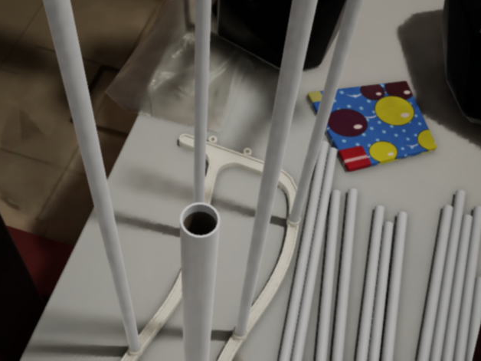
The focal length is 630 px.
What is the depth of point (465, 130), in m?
0.812
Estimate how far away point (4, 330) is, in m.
1.173
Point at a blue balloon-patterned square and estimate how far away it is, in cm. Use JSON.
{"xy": [368, 129], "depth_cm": 80.0}
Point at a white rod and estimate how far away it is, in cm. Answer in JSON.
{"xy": [300, 25], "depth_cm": 29.0}
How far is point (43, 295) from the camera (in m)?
1.399
